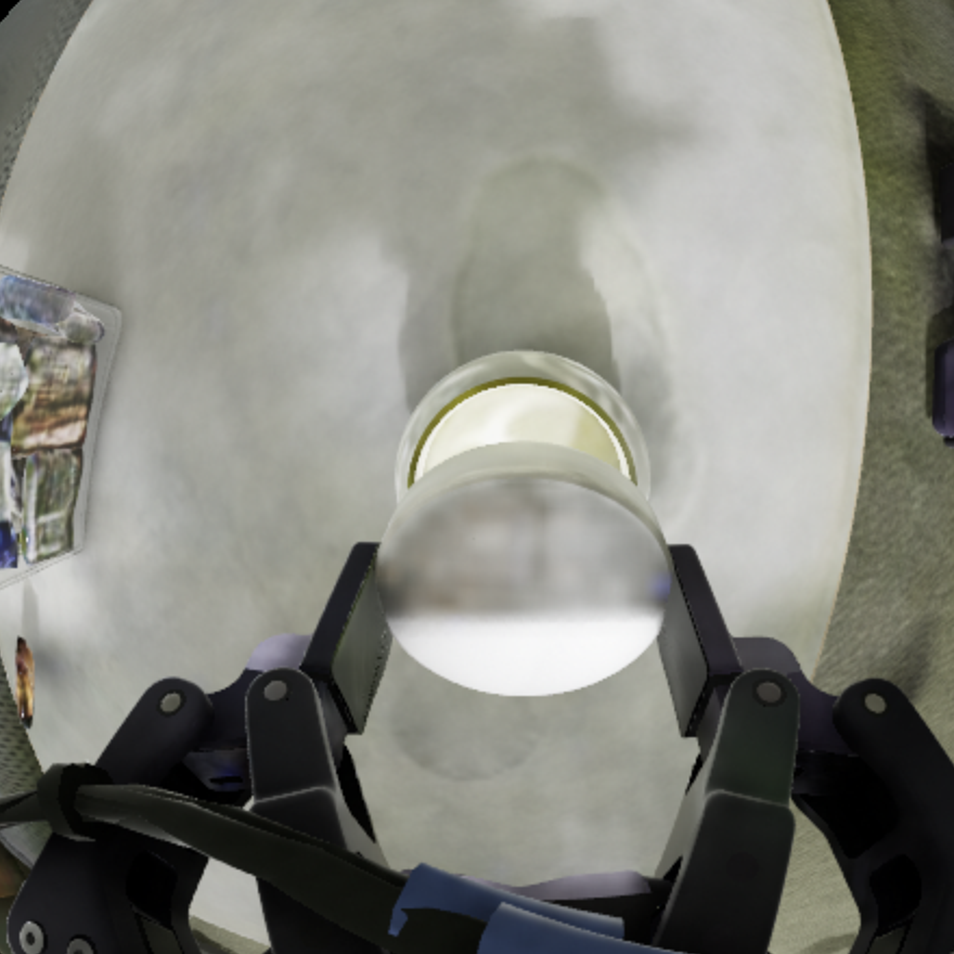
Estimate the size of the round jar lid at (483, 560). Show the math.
Real span ~ 5.9 cm
Edge pixels: (382, 540), (667, 597)
Span in pixels = sqrt((667 - 382)**2 + (597 - 540)**2) = 291 px
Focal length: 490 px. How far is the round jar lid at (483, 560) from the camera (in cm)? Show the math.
Distance = focal length * real span / span in pixels = 490 * 5.9 / 291 = 9.9 cm
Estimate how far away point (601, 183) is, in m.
0.169
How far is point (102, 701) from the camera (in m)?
0.202
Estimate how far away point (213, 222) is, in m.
0.167
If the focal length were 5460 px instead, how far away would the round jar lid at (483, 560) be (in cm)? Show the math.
Distance = focal length * real span / span in pixels = 5460 * 5.9 / 291 = 110.7 cm
